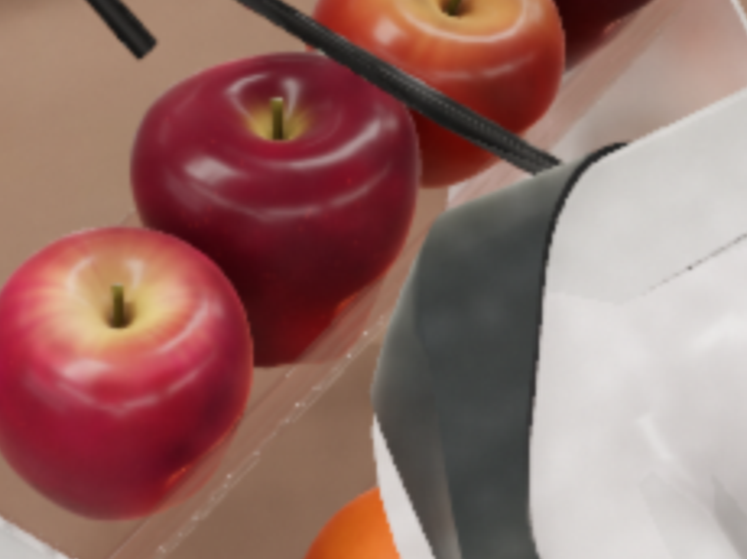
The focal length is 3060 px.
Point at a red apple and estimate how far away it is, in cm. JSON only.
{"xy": [151, 362], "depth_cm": 83.9}
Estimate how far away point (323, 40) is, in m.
0.56
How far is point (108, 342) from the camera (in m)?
0.84
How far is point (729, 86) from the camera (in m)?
1.05
